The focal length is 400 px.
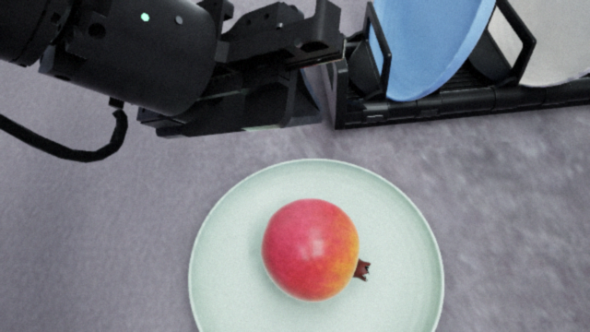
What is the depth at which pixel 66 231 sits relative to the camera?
0.374 m

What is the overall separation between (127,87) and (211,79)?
1.73 inches

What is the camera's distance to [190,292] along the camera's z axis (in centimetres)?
30.3

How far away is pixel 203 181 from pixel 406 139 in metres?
0.218

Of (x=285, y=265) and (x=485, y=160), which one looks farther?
(x=485, y=160)

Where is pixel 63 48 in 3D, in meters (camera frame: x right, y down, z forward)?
(-0.093, -0.047, 0.158)

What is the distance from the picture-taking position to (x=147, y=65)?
16.4 centimetres

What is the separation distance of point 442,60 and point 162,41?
0.958 feet

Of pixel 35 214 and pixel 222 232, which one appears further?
pixel 35 214

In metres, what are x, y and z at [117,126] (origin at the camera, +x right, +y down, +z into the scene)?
(-0.091, -0.020, 0.202)

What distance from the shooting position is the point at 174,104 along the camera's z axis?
18.6 centimetres

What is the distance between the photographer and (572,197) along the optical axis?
0.376 meters

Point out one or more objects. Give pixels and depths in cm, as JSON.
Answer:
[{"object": "red pomegranate", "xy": [302, 265], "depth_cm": 26.7}]

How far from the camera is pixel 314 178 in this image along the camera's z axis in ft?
1.249

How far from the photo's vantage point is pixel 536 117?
1.429 ft

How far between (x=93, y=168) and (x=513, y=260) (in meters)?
0.415

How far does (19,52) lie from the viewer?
14.1 cm

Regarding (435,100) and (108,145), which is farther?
(435,100)
